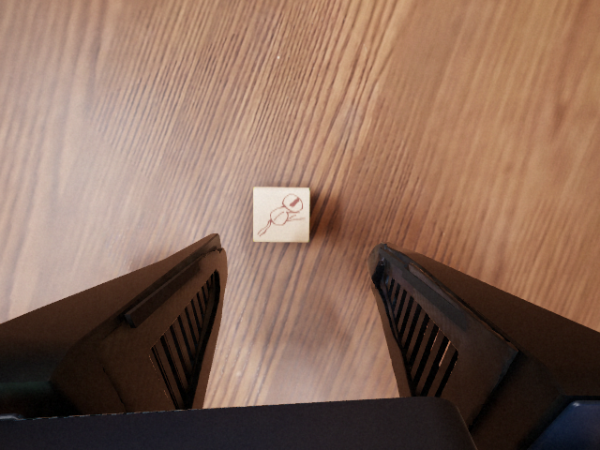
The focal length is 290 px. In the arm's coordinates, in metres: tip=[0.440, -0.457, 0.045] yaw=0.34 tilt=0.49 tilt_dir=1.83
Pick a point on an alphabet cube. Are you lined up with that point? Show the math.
Alphabet cube: pixel (273, 215)
Spot straight below the gripper: (295, 240)
Offset right in the picture: about -0.012 m
Offset up in the picture: about 0.014 m
Picture right, in the arm's axes = (cos(yaw), sin(yaw)) = (cos(0.34), sin(0.34)) = (0.943, 0.333)
Picture up, in the arm's axes = (-sin(yaw), cos(yaw)) = (-0.333, 0.943)
Move = offset right * picture right + offset up * picture up = -0.012 * (0.943, 0.333) + 0.014 * (-0.333, 0.943) = (-0.016, 0.009) m
Goal = tip + move = (0.440, -0.457) + (-0.016, 0.009) = (0.424, -0.448) m
Length of the move = sqrt((-0.016)^2 + 0.009^2) = 0.018 m
Lined up (within 0.02 m)? 0.018 < 0.02, so yes
